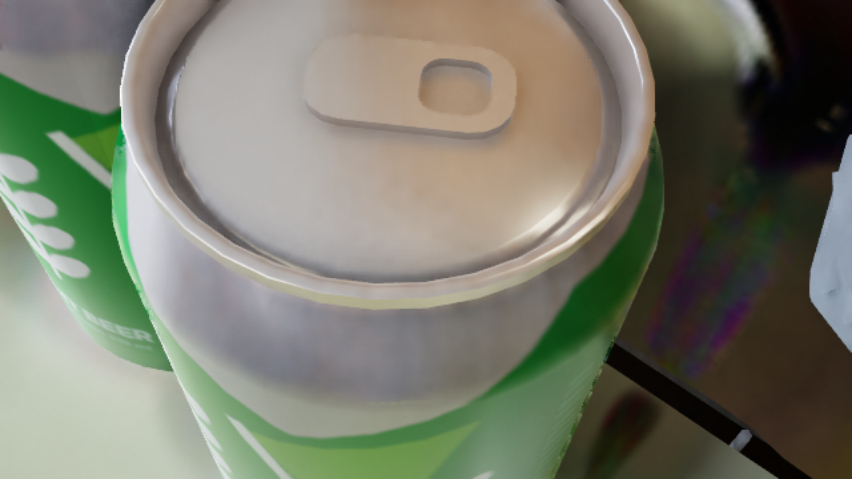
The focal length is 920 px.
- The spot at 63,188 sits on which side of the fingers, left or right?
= left
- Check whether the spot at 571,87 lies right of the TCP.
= yes
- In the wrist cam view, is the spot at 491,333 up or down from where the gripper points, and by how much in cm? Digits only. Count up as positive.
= -1.6
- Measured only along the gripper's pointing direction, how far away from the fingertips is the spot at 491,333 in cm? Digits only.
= 0.7
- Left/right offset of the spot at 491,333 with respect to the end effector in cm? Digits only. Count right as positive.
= 1.0
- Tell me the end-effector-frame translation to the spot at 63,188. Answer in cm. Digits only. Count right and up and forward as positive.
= [-4.8, -2.6, 6.1]
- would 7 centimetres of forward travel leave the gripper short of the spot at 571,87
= no
